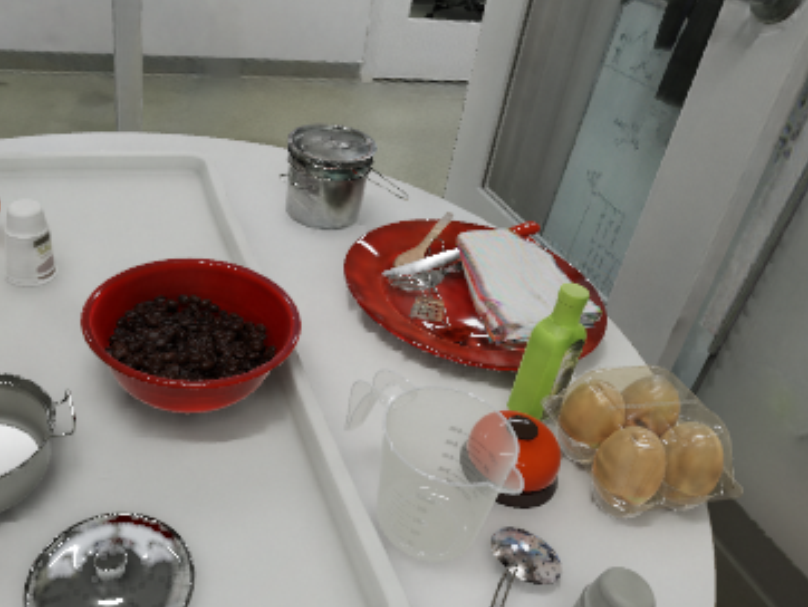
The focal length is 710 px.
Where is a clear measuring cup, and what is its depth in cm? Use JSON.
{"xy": [436, 521], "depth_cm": 41.7}
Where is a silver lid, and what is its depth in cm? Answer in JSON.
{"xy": [110, 590], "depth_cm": 39.0}
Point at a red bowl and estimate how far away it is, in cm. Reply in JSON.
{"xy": [108, 297], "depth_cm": 55.7}
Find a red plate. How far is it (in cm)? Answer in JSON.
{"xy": [364, 264], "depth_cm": 71.7}
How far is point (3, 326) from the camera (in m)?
0.58
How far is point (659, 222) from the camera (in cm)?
134.5
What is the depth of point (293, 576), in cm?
42.7
